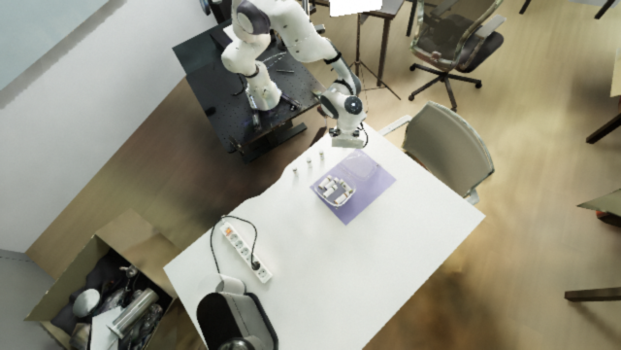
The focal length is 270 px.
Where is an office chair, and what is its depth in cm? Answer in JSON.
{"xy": [450, 27], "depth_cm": 172.8}
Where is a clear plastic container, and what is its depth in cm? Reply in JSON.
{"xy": [353, 167], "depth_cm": 129.0}
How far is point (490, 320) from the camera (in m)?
1.608
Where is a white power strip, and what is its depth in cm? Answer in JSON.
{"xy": [241, 247], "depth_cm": 120.9}
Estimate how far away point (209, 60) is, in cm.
177.7
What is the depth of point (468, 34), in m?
1.650
